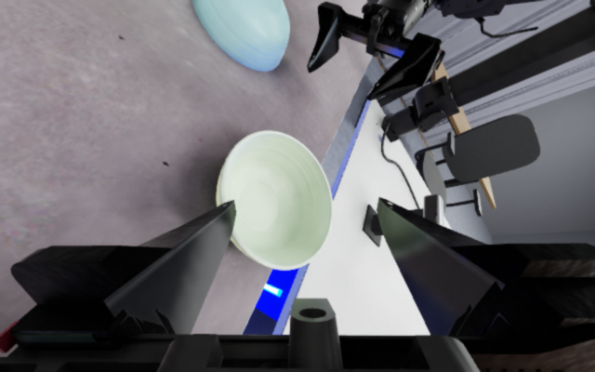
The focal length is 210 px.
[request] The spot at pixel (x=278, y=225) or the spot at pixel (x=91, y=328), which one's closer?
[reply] Closer: the spot at pixel (x=91, y=328)
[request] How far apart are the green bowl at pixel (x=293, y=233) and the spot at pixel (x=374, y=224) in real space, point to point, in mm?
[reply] roughly 208 mm
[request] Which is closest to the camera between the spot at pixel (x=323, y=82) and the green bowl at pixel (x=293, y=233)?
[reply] That's the green bowl at pixel (x=293, y=233).
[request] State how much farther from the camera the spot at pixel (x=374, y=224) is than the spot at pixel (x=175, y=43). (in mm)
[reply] That's about 168 mm.
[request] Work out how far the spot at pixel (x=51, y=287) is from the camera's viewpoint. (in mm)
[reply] About 61 mm from the camera.
